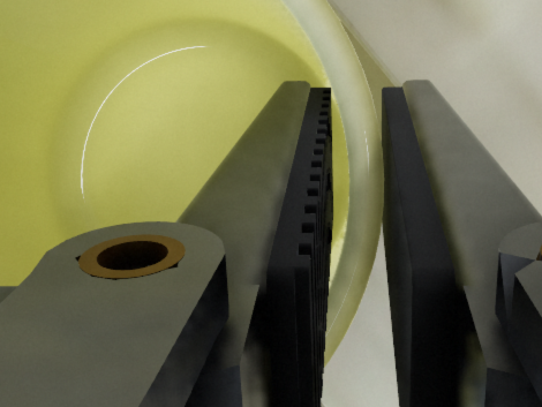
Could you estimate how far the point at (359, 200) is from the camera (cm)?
The point at (359, 200) sits about 9.2 cm away.

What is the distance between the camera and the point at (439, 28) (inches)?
Depth: 6.3 in.

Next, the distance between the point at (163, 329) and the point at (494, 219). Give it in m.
Approximately 0.032 m.

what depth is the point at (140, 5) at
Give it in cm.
Roughly 15.8 cm from the viewpoint.

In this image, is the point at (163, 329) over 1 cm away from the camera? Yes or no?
yes

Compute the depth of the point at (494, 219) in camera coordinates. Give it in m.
Approximately 0.058 m.

